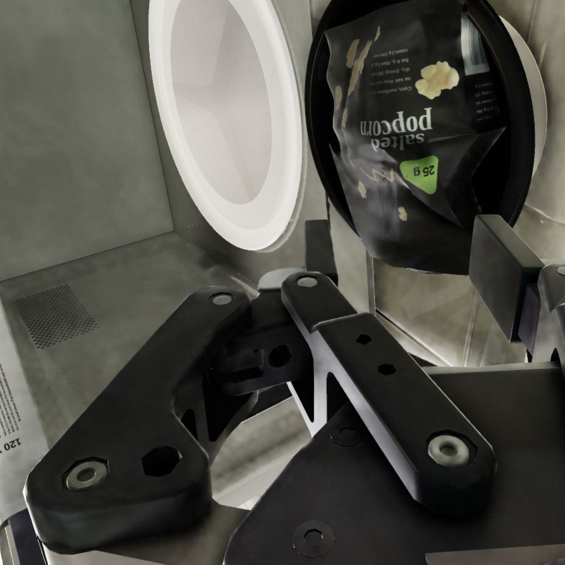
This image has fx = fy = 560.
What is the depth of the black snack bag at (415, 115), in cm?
28.2
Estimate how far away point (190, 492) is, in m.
0.074
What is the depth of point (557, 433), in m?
0.084
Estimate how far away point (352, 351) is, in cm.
9.3
